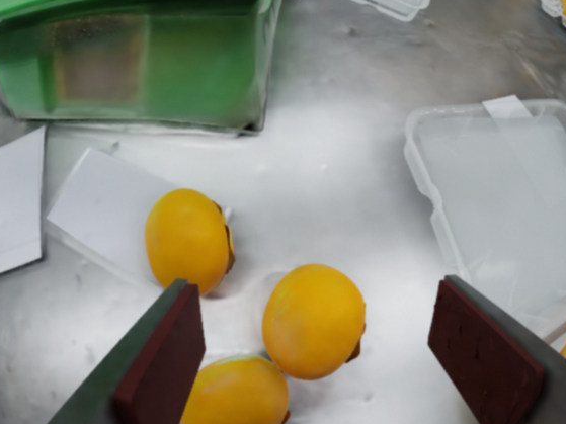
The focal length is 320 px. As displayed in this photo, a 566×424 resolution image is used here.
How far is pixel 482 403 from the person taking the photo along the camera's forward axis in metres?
0.050

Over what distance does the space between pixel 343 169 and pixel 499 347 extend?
17.1 cm

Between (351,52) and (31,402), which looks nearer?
(31,402)

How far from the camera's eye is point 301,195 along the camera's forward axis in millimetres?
201

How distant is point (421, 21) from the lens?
294 mm

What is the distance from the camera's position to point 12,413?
0.425 ft

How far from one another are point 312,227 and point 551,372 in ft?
0.531

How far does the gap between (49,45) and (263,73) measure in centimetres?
15.6

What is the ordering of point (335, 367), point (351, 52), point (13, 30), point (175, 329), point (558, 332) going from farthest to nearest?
point (351, 52) > point (558, 332) > point (13, 30) > point (335, 367) > point (175, 329)

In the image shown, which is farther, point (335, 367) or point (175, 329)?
point (335, 367)

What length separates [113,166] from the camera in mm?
200

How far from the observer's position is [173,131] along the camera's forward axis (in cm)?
21.5

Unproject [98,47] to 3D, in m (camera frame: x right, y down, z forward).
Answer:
(-0.119, -0.105, 0.164)

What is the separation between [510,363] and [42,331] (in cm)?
23.0

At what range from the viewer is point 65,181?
19.5cm

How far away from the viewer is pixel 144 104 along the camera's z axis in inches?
7.71

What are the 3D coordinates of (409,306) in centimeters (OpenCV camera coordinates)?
(7.6, 5.7, 17.8)
